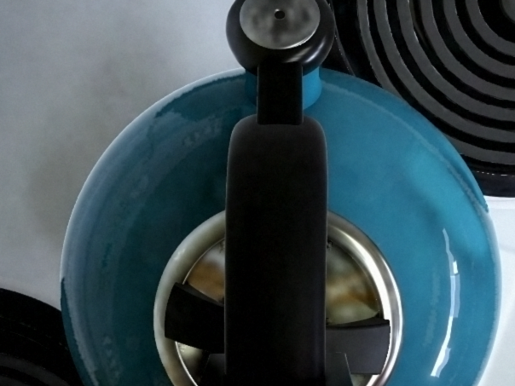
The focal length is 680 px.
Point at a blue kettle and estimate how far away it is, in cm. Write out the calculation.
Pixel: (447, 262)
Edges: (78, 196), (483, 196)
Span in the image = 483 - 78 = 405 px
Real span ≈ 16.9 cm
Distance from the camera = focal length · real span / span in the image = 680 · 16.9 / 405 = 28.4 cm
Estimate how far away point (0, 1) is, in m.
0.389
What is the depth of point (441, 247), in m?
0.264
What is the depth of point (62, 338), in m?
0.407
